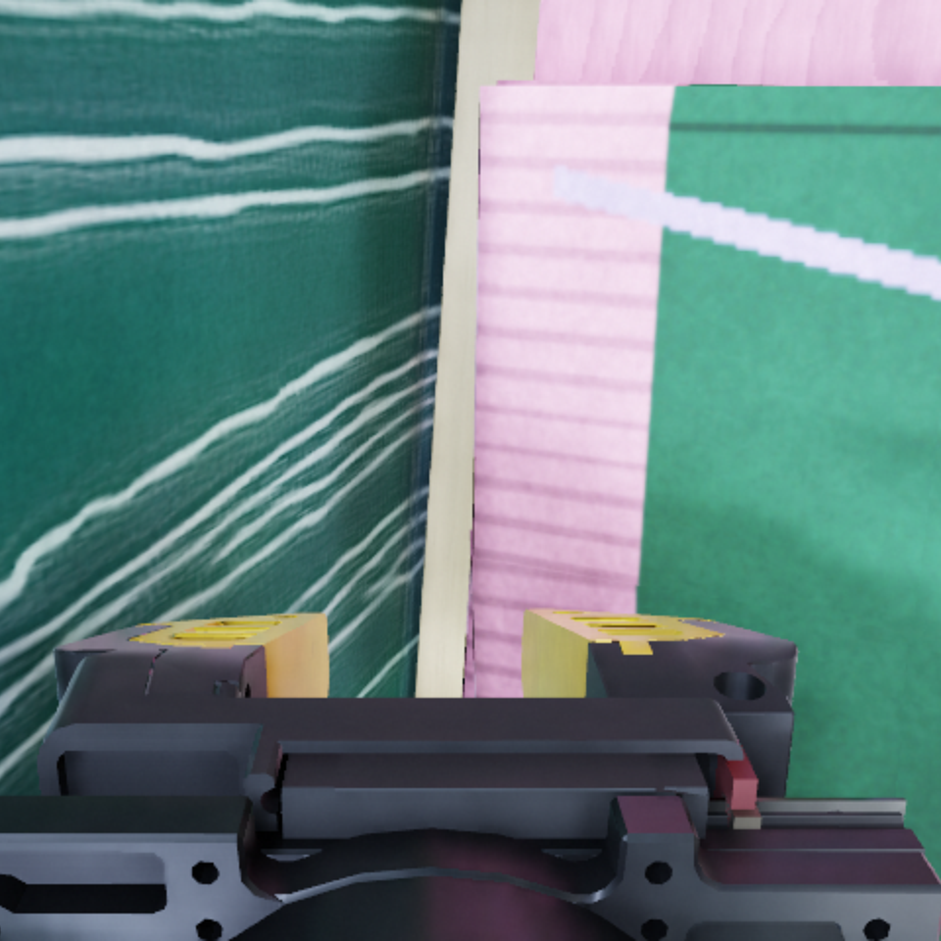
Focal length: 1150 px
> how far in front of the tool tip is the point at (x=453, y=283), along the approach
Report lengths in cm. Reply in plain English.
10.2 cm along the approach axis.
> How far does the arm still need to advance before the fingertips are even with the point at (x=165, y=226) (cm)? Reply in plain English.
Roughly 0.9 cm.
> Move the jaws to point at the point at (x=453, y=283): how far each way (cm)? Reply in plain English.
Correction is 0.7 cm to the right and 4.9 cm up.
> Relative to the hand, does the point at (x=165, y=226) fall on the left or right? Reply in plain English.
That's left.
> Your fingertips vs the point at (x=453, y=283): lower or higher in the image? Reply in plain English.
The fingertips are lower in the image.
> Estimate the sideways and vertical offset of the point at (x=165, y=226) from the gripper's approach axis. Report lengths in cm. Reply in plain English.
To center the point at (x=165, y=226) on the tool axis, the gripper moves 4.3 cm to the left and 7.3 cm up.
